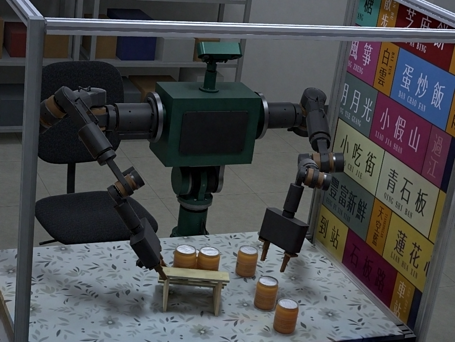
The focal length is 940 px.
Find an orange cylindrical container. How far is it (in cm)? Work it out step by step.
Position in the image: (205, 257)
Edges: (197, 257), (219, 259)
Size in the image = √((219 − 197)² + (259 − 257)²) = 22 px
Real size ≈ 6.5 cm
Distance from the camera = focal length × real size ÷ size in the image = 940 × 6.5 ÷ 22 = 277.7 cm
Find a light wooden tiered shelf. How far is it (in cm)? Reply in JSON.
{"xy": [213, 279], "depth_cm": 269.3}
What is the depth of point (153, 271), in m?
2.951
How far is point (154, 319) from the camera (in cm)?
268.6
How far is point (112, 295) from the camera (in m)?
2.784
